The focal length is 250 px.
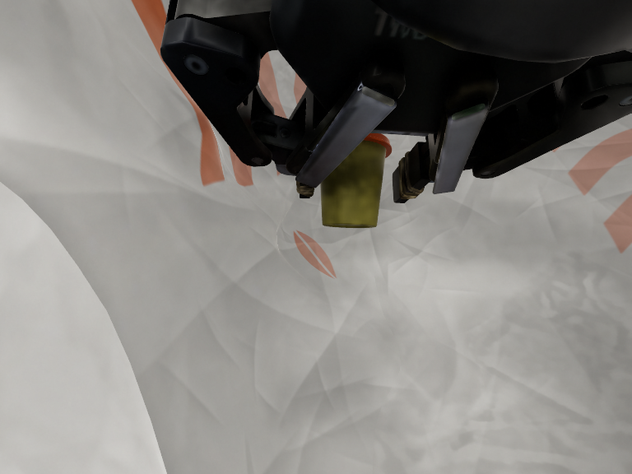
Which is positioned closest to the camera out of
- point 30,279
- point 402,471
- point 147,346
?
point 30,279

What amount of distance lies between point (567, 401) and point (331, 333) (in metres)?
0.105

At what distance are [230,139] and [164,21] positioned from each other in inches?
2.49

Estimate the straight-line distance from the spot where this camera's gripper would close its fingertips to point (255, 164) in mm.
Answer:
76

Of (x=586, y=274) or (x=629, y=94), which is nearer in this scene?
(x=629, y=94)

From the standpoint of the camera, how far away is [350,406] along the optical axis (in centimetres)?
11.8

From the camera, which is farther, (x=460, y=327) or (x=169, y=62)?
(x=460, y=327)

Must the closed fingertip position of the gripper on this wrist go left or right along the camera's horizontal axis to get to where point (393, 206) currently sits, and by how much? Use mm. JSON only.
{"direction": "right", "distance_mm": 34}

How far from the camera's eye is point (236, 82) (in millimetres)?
70

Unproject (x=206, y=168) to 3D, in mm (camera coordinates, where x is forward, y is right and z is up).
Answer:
(99, -43, 27)

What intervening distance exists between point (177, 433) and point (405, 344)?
0.119 metres

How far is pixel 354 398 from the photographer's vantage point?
12.1cm

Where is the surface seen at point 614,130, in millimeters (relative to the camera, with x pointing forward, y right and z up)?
(176, 209, 75)

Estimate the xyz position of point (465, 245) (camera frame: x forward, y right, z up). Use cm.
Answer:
(16.0, 9.5, -0.6)

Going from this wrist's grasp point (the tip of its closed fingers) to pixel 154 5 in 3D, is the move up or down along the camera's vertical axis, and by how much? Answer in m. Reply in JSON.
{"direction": "up", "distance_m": 0.062}

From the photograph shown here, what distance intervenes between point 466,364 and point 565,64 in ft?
0.420

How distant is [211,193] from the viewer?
0.098 meters

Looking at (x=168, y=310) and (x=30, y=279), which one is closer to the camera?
(x=30, y=279)

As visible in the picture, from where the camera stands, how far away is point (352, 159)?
0.148 metres

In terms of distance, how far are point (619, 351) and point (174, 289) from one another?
0.587 feet

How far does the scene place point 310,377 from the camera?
4.68 inches

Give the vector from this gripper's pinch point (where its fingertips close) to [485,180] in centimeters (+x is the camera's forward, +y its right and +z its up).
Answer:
(1.0, 9.8, 0.8)

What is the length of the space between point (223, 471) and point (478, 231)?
17.4cm

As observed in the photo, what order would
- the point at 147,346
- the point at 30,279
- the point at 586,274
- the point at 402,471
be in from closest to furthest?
the point at 30,279
the point at 147,346
the point at 402,471
the point at 586,274

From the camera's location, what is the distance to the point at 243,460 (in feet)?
0.232

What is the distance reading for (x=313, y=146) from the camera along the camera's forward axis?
92 mm

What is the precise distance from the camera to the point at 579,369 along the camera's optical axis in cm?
11.5
